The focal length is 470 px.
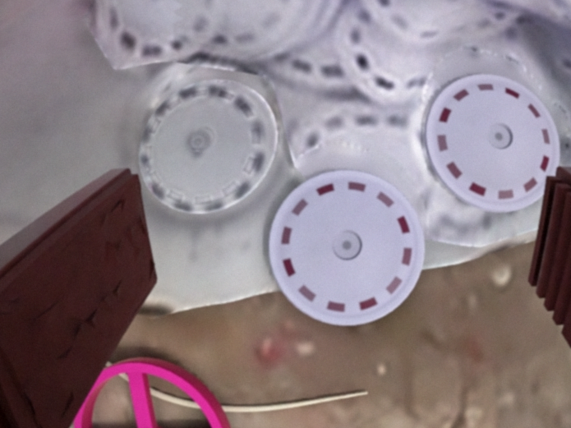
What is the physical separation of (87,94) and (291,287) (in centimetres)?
10.5

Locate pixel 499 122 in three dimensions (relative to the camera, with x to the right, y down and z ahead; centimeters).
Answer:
(7.5, -3.3, 14.9)

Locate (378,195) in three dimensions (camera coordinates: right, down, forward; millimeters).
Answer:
(31, -6, 154)

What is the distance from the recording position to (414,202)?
0.513ft

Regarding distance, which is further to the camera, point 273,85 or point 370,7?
point 273,85

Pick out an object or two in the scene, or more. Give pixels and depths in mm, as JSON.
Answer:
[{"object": "white disc", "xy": [351, 241], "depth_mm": 150}]

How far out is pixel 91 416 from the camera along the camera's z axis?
0.164 meters

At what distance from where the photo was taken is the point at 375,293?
149mm

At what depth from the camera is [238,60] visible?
0.170m

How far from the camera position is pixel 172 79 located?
178 mm

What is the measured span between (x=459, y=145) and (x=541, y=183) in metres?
0.034

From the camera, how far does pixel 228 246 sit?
161 mm

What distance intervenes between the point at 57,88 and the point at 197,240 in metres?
0.077

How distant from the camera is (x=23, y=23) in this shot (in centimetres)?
13.1

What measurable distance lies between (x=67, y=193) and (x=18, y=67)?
4.7cm

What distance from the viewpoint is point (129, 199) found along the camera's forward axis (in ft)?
0.237
